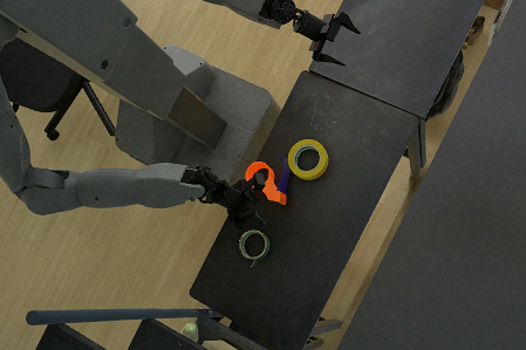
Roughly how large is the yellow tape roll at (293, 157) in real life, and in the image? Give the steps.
Real size ≈ 11.5 cm
Edge pixels: (294, 173), (322, 145)
Size in the image = √((322 − 294)² + (173 − 145)²) = 40 px
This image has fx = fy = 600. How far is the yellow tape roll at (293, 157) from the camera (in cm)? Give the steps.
Depth = focal length × real size / size in the image = 600 × 11.5 / 40 = 172.5 cm
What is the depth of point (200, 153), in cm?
246.3
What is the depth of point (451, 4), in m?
1.769
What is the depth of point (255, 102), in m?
2.427
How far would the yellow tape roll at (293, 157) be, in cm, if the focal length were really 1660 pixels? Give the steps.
Depth = focal length × real size / size in the image = 1660 × 11.5 / 40 = 477.2 cm
